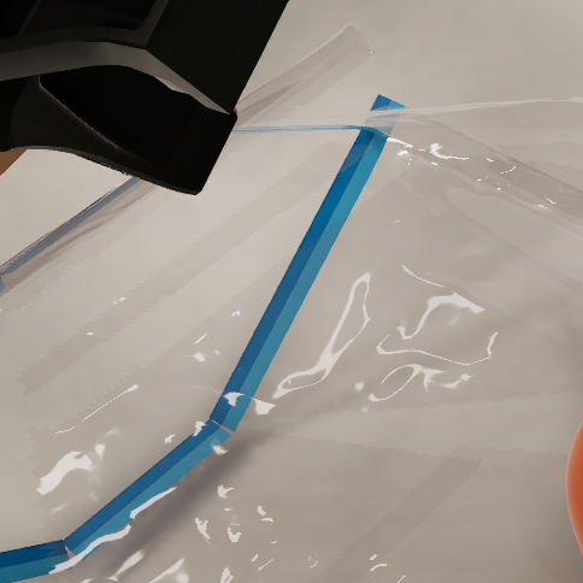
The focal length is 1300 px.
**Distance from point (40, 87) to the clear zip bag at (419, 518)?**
12.0 cm

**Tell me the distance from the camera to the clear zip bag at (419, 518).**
27.5 cm

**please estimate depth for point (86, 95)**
25.2 cm

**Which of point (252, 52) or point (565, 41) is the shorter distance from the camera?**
point (252, 52)

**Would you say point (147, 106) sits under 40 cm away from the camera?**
yes

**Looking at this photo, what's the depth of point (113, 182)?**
54.9 cm

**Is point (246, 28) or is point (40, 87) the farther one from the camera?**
point (40, 87)

